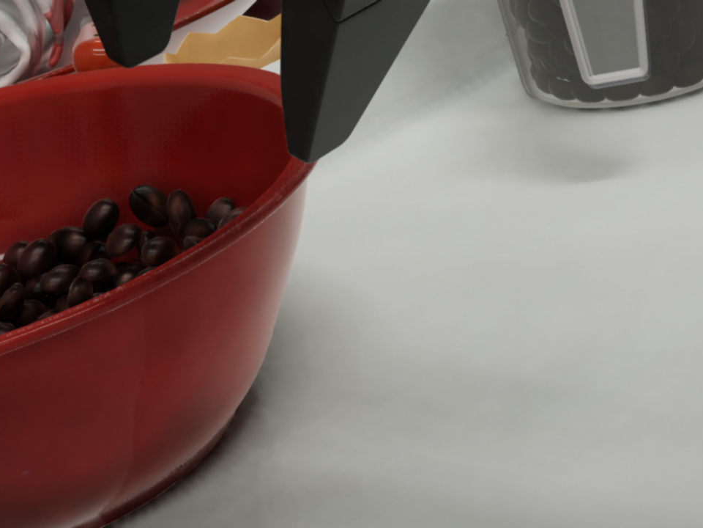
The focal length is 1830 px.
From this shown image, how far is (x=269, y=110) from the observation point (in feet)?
1.31

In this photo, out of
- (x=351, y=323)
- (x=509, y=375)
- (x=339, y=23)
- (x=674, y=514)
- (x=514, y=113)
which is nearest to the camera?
(x=339, y=23)

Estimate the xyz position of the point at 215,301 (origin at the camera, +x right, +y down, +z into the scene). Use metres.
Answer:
(-0.025, 0.007, 0.333)

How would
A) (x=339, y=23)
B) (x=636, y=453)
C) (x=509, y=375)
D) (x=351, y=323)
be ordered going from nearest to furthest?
(x=339, y=23) → (x=636, y=453) → (x=509, y=375) → (x=351, y=323)

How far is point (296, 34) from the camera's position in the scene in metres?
0.27

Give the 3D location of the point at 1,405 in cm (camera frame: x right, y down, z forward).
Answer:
(-6.0, 2.4, 31.4)

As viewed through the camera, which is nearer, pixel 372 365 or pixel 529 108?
pixel 372 365

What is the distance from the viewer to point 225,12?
62.2 centimetres

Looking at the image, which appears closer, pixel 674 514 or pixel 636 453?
pixel 674 514

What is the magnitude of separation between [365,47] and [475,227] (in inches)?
6.94

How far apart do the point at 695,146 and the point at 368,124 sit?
0.10 meters

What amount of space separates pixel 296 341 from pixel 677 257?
0.09m

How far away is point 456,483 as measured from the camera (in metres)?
0.34

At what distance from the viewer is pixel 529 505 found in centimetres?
32.8

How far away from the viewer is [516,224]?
0.44 metres

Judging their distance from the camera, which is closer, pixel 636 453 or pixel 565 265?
pixel 636 453

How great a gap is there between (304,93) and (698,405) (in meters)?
0.11

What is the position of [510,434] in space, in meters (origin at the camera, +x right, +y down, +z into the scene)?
(0.031, 0.033, 0.352)

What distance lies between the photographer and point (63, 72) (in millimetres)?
583

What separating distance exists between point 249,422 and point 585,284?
8.1 cm

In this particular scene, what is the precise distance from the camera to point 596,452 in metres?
0.34

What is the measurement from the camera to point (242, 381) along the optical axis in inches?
14.27
